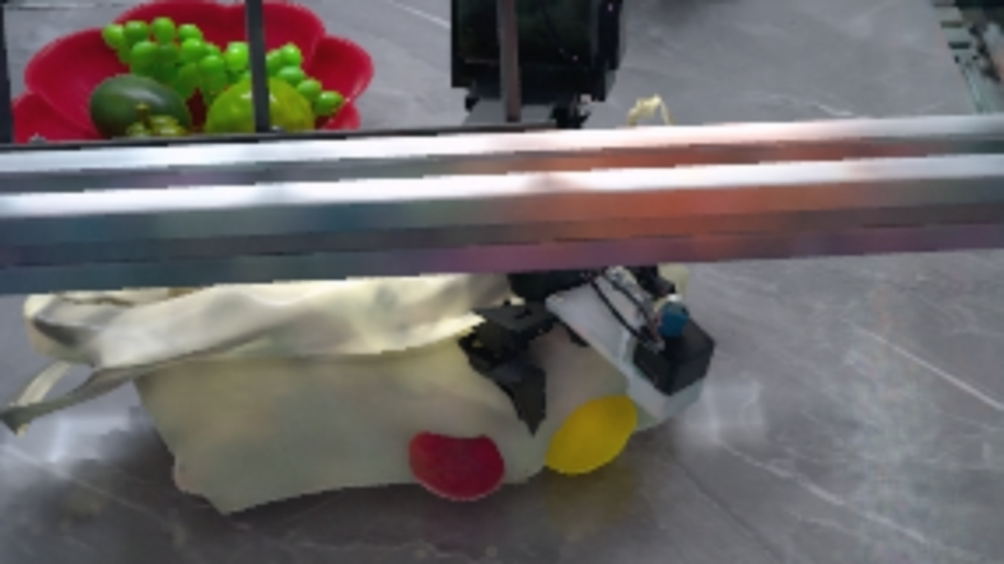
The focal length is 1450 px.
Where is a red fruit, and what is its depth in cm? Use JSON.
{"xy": [467, 464], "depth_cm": 80.3}
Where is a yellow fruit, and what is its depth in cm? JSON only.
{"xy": [610, 418], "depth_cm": 82.0}
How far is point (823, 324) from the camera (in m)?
0.95
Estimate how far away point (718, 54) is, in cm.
115.8
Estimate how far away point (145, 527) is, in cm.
82.1
